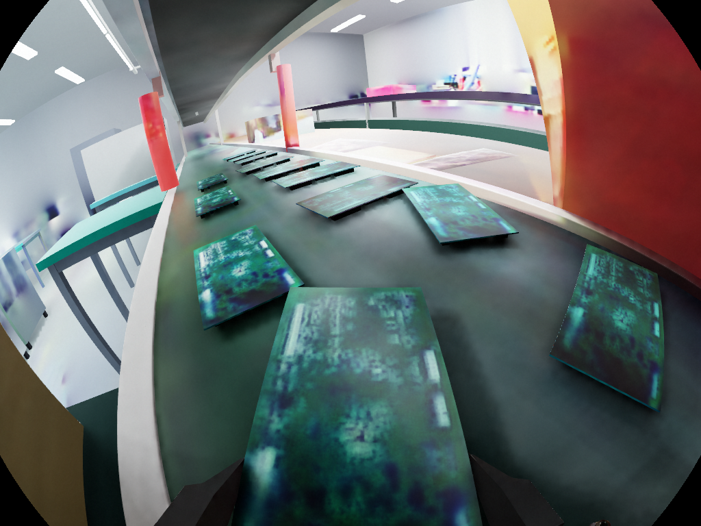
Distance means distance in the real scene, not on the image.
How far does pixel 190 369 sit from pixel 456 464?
0.200 meters

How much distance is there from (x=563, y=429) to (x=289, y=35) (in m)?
1.024

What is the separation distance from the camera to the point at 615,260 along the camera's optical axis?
0.197 m

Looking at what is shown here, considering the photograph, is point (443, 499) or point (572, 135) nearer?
point (443, 499)

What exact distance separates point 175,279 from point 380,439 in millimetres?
322

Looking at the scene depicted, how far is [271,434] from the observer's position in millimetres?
106

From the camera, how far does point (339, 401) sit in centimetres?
12.3

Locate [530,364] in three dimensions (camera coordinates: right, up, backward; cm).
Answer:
(12.2, -6.9, -15.1)

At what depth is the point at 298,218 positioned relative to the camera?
41.4cm

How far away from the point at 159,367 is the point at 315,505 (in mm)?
188

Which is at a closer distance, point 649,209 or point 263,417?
point 263,417

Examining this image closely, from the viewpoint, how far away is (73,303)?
710 mm

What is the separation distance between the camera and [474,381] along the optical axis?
15.2 cm

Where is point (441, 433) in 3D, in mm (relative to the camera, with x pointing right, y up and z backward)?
(42, -78, -105)

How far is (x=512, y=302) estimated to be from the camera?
203 mm

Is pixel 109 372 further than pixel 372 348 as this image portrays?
Yes

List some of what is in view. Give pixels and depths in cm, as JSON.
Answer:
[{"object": "green circuit board", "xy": [337, 204], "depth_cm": 40.2}]

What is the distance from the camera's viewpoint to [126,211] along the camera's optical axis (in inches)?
31.84
